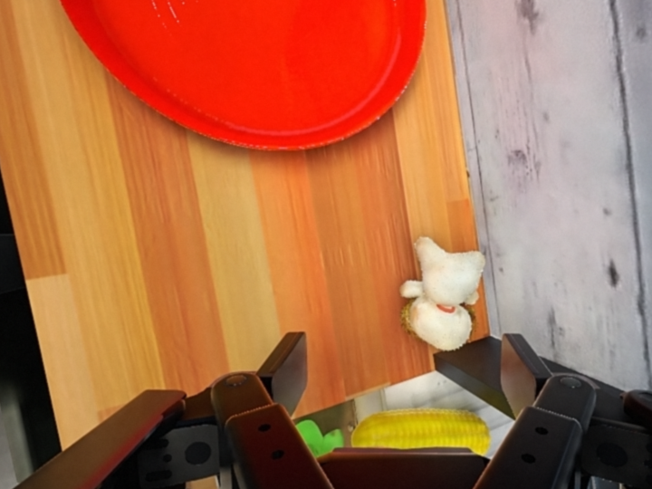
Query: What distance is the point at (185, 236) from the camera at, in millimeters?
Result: approximately 222 millimeters
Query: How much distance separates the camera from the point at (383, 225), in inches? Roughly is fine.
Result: approximately 10 inches
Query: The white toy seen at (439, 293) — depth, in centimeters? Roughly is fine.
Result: approximately 22 centimeters
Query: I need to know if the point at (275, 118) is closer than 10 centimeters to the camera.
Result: nope
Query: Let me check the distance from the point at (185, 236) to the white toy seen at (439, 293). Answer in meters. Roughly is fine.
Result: approximately 0.14 meters
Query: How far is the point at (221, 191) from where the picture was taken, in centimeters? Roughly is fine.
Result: approximately 22 centimeters
